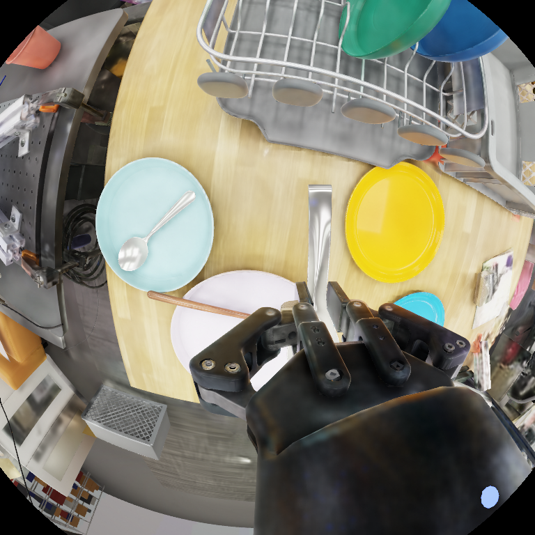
- Robot: what's my move to the turquoise plate at (134, 191) in my own frame, on all axes?
A) 224 mm left, 85 mm down, 135 mm forward
B) 224 mm right, 85 mm down, 135 mm forward
C) 224 mm left, 85 mm up, 135 mm forward
D) 224 mm right, 85 mm up, 135 mm forward
- C
- Suppose you drive the end effector forward by 100 mm. Would you still come up short of the yellow-orange plate at (396, 201)?
A) No
B) Yes
- B
- How far above or below the gripper's pointing line is the dish rack at (273, 50) in the wrist camera image?
A) 265 mm down
B) 265 mm up
- B
